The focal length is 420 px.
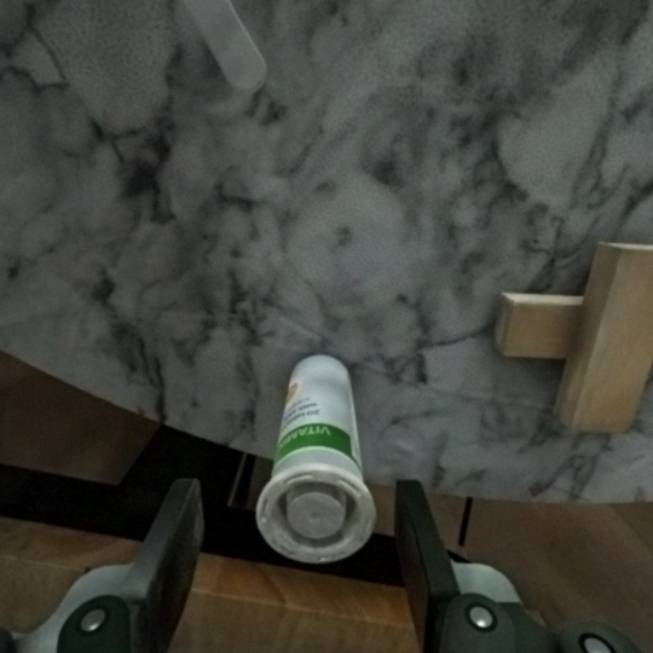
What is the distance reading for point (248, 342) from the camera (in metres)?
0.196

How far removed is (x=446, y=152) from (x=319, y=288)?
0.075 m

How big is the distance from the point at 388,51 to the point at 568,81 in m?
0.069

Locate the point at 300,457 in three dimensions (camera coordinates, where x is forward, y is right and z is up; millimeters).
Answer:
(125, -8, -38)

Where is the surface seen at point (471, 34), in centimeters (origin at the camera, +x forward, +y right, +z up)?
(15.6, 5.3, 10.7)

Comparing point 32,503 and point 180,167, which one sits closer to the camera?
point 180,167

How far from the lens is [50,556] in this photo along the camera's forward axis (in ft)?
0.927

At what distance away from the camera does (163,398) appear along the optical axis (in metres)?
0.205

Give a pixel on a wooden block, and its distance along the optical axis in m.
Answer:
(585, 399), 0.171 m

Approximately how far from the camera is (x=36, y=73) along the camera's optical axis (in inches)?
6.27

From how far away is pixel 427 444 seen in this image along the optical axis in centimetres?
21.4

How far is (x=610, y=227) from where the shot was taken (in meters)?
0.179

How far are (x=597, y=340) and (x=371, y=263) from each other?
9.2cm

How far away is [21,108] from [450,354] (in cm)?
20.5

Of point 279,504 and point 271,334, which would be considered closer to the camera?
point 279,504

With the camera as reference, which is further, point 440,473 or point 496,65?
point 440,473

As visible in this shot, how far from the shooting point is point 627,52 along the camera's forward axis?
158 mm

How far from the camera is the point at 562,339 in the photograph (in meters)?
0.179
